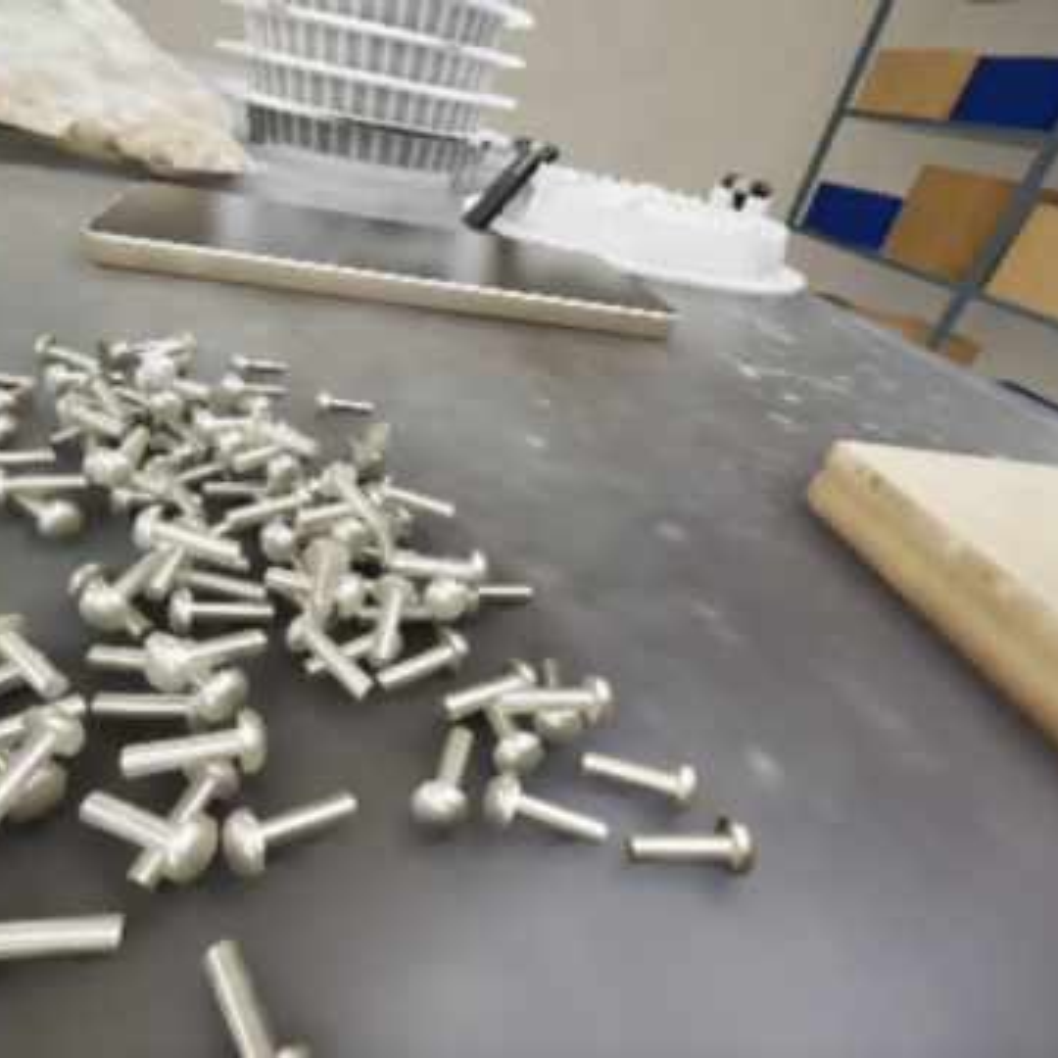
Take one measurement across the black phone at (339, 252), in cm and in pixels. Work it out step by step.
Real size ≈ 16.8 cm
Endpoints: (91, 219), (655, 294)
Size in the image = √((655 - 91)² + (294 - 219)²) = 569 px
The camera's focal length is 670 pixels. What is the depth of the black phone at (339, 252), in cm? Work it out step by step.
Depth = focal length · real size / size in the image = 670 · 16.8 / 569 = 19.8 cm
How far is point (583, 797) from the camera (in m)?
0.066
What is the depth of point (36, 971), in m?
0.046
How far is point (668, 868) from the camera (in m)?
0.061
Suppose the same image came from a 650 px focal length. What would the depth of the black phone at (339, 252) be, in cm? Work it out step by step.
Depth = focal length · real size / size in the image = 650 · 16.8 / 569 = 19.2 cm
